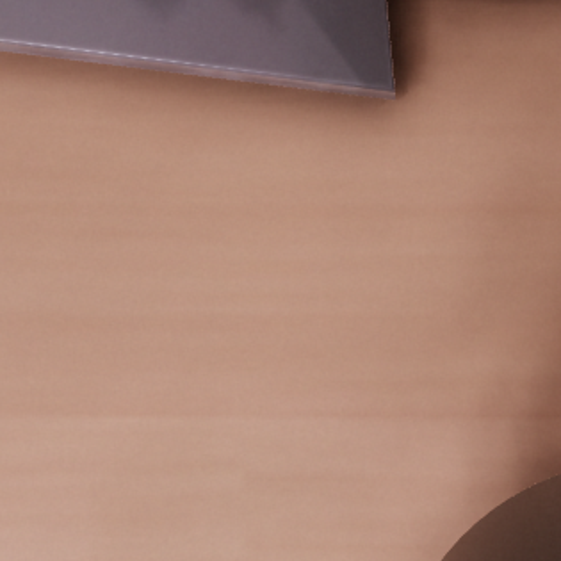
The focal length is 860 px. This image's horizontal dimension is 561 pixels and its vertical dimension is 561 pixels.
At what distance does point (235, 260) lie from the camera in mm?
191

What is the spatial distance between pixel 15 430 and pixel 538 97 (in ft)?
0.436

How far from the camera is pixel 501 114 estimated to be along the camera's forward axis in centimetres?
18.2

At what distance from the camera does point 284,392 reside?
0.189 meters

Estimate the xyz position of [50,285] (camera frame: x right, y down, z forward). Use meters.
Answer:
(-0.048, 0.002, 0.197)

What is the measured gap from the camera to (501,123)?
18.2 centimetres

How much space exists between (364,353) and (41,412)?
0.071 meters

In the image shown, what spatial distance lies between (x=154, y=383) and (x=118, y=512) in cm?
3.0

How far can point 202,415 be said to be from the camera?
0.628 ft

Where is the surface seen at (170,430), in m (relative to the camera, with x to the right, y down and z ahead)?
(-0.024, 0.033, 0.193)

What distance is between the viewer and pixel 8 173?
199 millimetres

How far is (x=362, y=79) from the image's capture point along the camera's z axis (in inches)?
7.00

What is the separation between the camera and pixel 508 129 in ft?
0.598

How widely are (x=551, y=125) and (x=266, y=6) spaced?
0.062m

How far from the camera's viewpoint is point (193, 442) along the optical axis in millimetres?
192

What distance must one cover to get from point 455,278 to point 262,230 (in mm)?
42

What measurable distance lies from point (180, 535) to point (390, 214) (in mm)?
84

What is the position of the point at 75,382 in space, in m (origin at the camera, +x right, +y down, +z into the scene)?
(-0.043, 0.023, 0.196)
